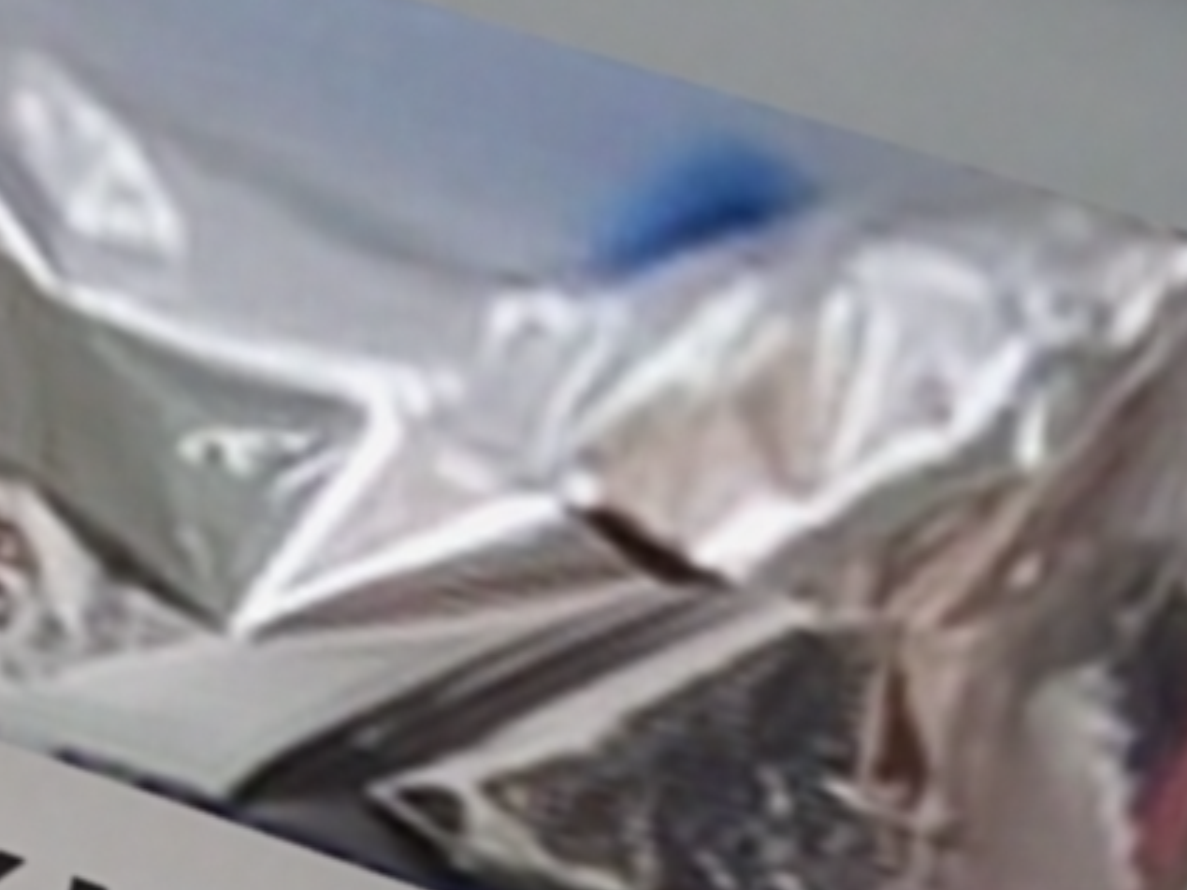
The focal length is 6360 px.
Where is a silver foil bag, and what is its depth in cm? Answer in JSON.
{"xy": [747, 487], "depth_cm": 45.8}
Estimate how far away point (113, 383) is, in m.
0.469
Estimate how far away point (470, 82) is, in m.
0.476
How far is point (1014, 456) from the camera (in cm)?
46.0
